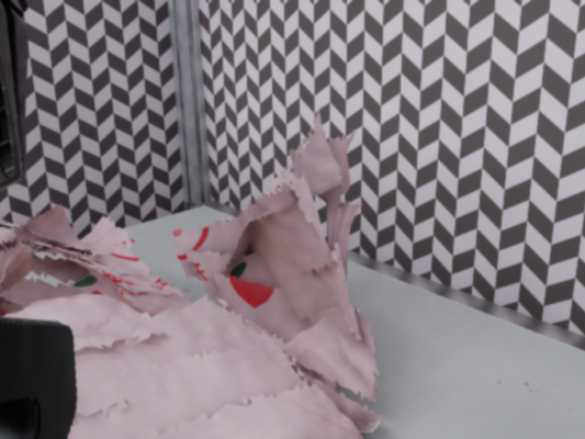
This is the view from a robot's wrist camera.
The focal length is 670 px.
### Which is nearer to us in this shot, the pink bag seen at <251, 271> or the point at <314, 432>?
the point at <314, 432>

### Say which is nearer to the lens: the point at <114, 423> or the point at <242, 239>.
the point at <114, 423>

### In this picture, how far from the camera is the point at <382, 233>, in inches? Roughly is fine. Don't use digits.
thirty inches

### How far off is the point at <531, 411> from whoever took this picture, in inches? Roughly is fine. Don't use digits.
nineteen inches

